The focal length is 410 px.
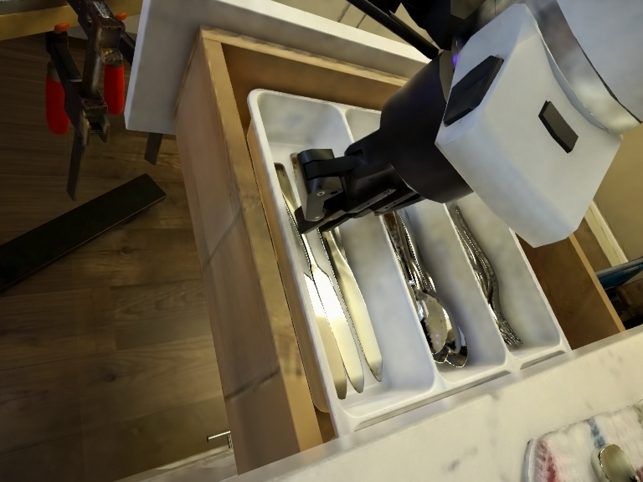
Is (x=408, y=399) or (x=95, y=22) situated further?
(x=95, y=22)

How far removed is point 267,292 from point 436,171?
113 mm

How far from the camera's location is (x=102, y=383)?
879 mm

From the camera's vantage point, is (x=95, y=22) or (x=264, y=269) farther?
(x=95, y=22)

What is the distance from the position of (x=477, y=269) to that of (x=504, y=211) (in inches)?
11.39

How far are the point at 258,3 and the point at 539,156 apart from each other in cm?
25.5

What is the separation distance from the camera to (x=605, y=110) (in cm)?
15.8

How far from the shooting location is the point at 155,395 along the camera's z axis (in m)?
0.918

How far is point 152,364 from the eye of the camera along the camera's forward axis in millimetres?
944

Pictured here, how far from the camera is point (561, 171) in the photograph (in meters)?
0.153

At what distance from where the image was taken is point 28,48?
1.150 metres

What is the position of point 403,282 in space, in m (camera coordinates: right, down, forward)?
(0.067, 0.034, 0.332)

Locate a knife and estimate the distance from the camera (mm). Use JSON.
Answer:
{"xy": [348, 349], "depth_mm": 336}

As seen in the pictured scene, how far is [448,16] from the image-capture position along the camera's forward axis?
0.673 feet

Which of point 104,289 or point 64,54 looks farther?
point 104,289

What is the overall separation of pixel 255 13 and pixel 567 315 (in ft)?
1.405

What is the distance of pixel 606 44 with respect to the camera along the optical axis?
0.143 m

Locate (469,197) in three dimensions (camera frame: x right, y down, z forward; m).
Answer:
(0.177, -0.052, 0.486)

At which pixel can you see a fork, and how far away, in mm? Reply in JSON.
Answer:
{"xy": [499, 315], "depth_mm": 444}
